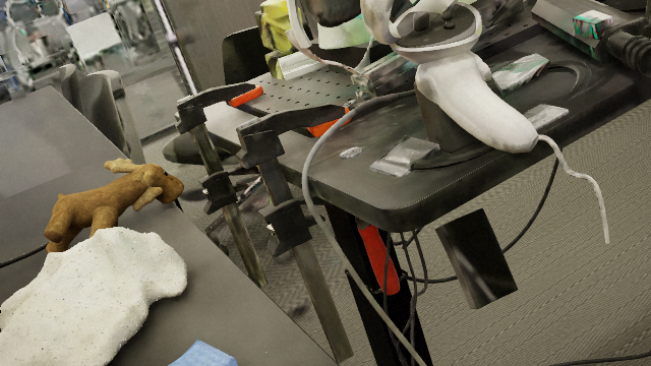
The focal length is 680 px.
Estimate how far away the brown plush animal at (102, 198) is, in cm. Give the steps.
True size ≈ 18.6 cm
Endpoints: (47, 224), (164, 170)
Apparent size = √((164 - 47)² + (224 - 170)²) = 129 px
Distance from the camera = focal length · true size / apparent size = 680 · 18.6 / 129 = 98.0 cm
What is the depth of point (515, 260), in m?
1.97
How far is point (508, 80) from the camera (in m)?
0.58
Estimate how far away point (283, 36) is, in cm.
83.9
